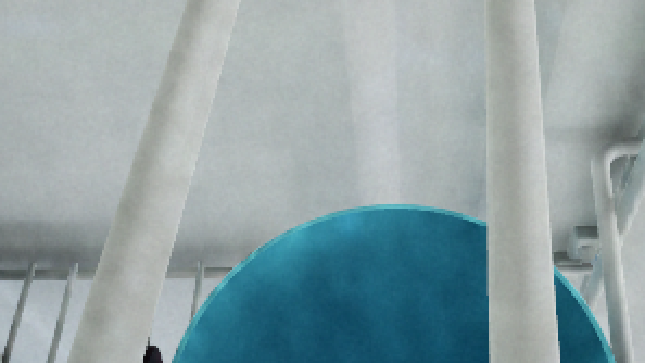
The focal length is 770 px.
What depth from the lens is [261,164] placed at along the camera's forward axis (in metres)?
0.217

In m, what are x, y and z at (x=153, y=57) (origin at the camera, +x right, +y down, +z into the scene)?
(-0.039, -0.029, 0.183)

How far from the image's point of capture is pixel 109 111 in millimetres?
201

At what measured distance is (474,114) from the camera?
20.2 cm

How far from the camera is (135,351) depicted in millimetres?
25

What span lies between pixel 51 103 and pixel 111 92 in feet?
0.055

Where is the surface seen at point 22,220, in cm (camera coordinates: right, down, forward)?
(-9.0, 1.1, 24.8)

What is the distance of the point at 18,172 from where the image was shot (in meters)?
0.226

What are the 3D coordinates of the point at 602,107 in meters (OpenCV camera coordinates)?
(0.069, -0.018, 0.183)

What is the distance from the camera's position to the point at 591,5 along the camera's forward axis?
0.513 feet

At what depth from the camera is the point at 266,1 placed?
0.166 meters

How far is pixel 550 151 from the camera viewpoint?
0.654ft

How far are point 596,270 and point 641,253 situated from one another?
0.174 feet

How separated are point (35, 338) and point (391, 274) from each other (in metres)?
0.219

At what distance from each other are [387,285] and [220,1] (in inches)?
5.65

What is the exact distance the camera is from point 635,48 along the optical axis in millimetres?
166
